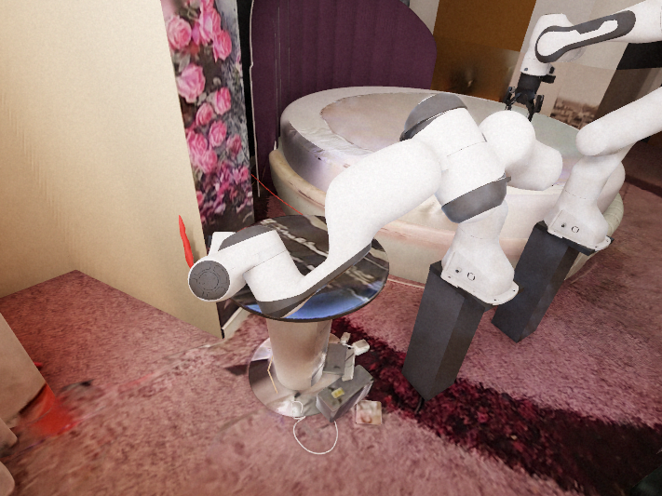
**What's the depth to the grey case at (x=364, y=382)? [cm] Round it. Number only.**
122

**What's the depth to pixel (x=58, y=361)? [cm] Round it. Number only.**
133

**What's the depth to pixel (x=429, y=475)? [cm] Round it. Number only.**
106

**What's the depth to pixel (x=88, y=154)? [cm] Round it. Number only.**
123

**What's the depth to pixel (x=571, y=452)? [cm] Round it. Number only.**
112

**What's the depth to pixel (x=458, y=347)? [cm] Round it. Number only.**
114

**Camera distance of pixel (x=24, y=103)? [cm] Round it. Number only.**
125

